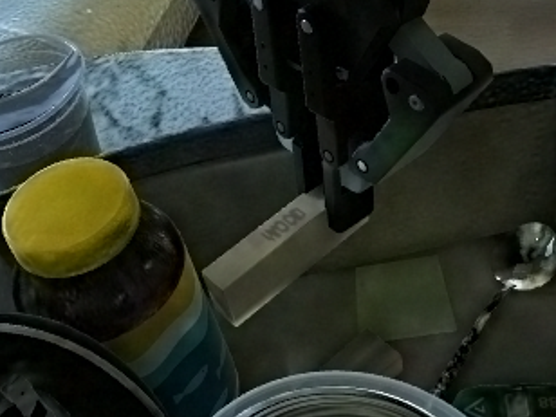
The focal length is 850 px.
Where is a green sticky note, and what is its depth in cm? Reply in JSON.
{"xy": [385, 302], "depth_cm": 46.7}
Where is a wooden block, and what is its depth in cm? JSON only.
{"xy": [302, 242], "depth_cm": 34.0}
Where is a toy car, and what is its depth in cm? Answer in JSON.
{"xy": [491, 405], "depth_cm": 40.1}
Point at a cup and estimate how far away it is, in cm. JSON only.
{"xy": [38, 56], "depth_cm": 52.8}
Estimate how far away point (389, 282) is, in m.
0.476
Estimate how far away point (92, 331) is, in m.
0.346
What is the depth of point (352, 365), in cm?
42.9
